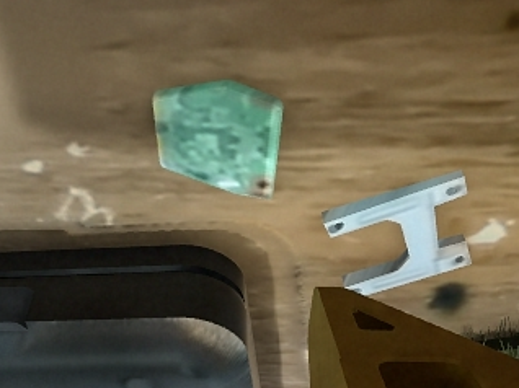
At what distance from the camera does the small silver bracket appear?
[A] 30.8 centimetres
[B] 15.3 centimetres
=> B
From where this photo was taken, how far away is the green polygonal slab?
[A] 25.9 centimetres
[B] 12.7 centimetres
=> B
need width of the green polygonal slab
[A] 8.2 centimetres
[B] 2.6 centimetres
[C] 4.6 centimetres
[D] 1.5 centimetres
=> B
